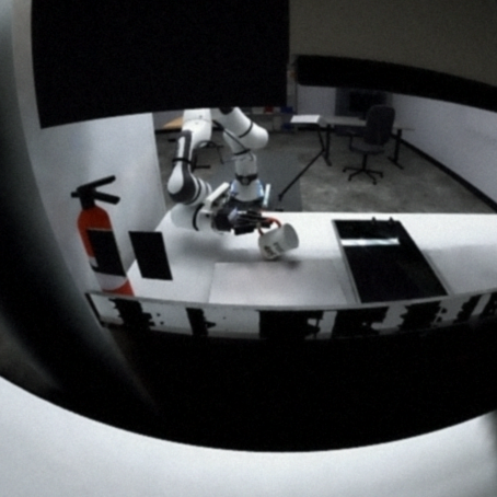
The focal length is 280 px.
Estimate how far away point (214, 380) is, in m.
0.74
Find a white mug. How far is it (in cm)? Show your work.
Position in the image: (272, 240)
Edge pixels: (258, 243), (293, 228)
Size in the image = √((293 - 258)² + (243 - 228)²) = 38 px
True size ≈ 11.7 cm
Distance = focal length × true size / size in the image = 280 × 11.7 / 38 = 86.2 cm
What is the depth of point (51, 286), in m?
0.64
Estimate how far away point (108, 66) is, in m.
0.35
